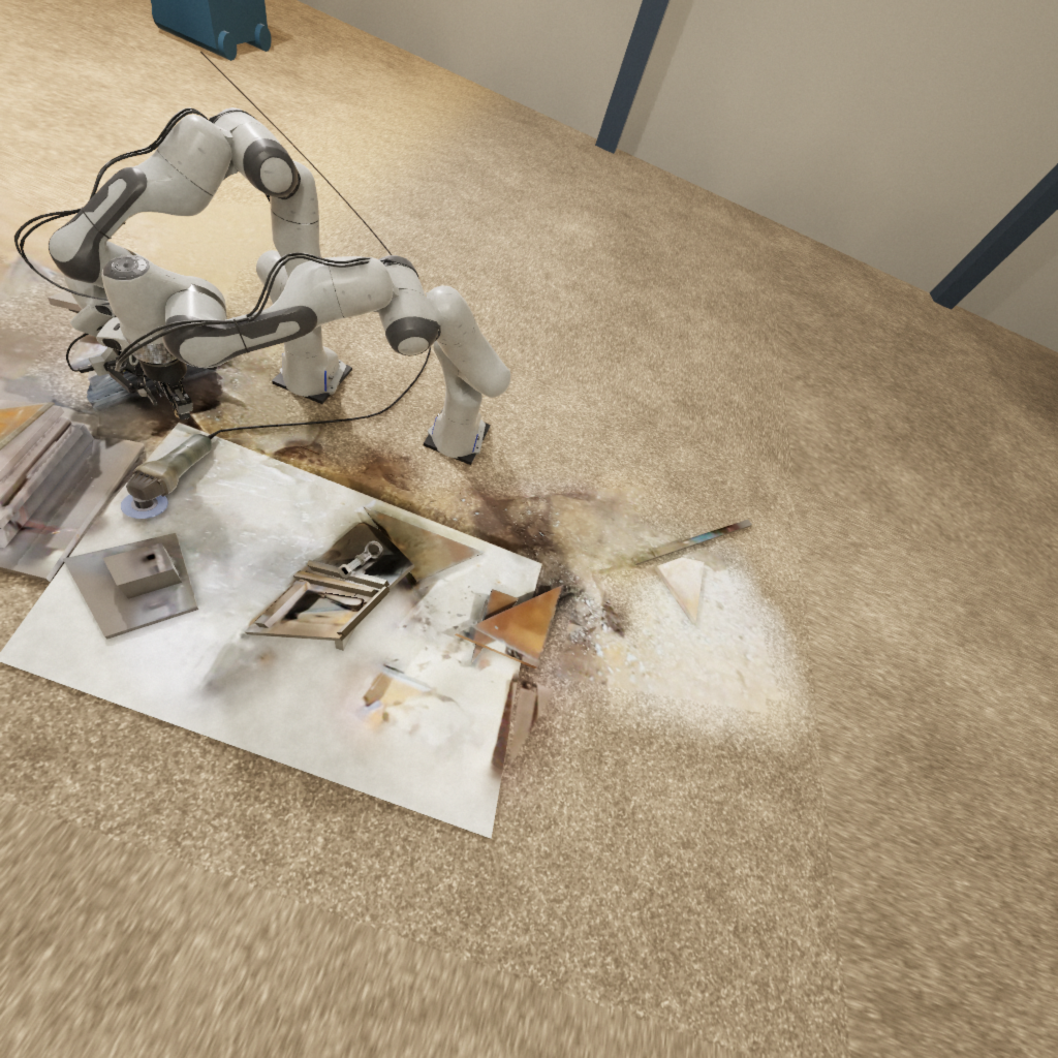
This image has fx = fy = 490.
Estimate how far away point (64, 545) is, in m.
1.13
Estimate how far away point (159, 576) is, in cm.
109.2
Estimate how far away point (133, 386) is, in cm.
107.5
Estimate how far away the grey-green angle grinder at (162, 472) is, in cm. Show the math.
Physical span: about 25.5 cm
Edges: (128, 516), (190, 437)
Span in the image = sqrt((190 - 128)^2 + (516 - 437)^2) = 100 px
Distance = focal length * physical span / span in the image = 490 * 25.5 / 100 = 125.0 cm
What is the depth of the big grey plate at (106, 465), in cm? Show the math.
Physical span: about 41.1 cm
Edges: (18, 574), (115, 438)
Span in the image = sqrt((115 - 18)^2 + (574 - 438)^2) = 167 px
Distance = focal length * physical span / span in the image = 490 * 41.1 / 167 = 120.6 cm
